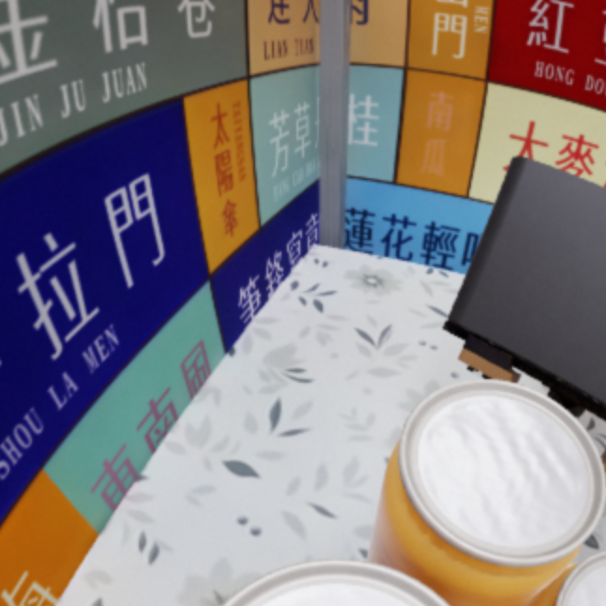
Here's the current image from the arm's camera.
What is the distance between the camera and the point at (284,342)? A rough figure will do. Don't use digits.
forty-seven centimetres

please estimate depth for the point at (121,177)
A rough figure will do. Don't use digits.
twenty-eight centimetres

Quick one: the point at (111,560) nearer the lens than the point at (231,257)?
yep

depth from camera for the point at (53,154)
A rough figure will do. Don't use digits.
twenty-two centimetres

Can you tell if the point at (137,595) is closer to the camera than the point at (192,383)?
yep

